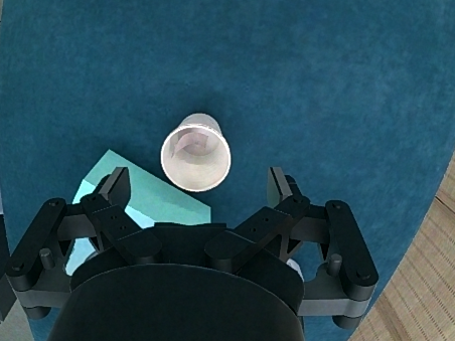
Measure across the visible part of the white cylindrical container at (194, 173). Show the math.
True size ≈ 7.4 cm
Edge pixels: (172, 180), (221, 131)
Size in the image = √((221 - 172)² + (180 - 131)²) = 69 px
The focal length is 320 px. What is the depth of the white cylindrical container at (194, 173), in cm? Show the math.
Distance = focal length × true size / size in the image = 320 × 7.4 / 69 = 34.3 cm
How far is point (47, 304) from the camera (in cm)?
9.8
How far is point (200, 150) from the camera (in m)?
0.400
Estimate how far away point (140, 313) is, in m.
0.056
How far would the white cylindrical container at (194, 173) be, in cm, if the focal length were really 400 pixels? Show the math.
Distance = focal length × true size / size in the image = 400 × 7.4 / 69 = 42.9 cm
